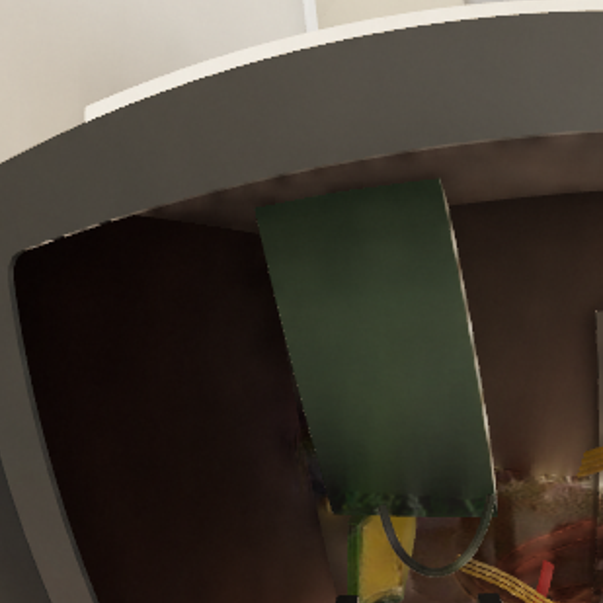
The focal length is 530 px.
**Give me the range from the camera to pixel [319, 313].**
17.3 centimetres

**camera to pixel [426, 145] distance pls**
6.6 centimetres

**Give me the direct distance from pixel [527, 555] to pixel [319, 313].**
16.8 centimetres

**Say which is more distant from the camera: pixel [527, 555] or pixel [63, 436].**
Pixel [527, 555]

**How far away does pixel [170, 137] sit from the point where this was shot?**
7.8 centimetres

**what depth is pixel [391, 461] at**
16.8 centimetres

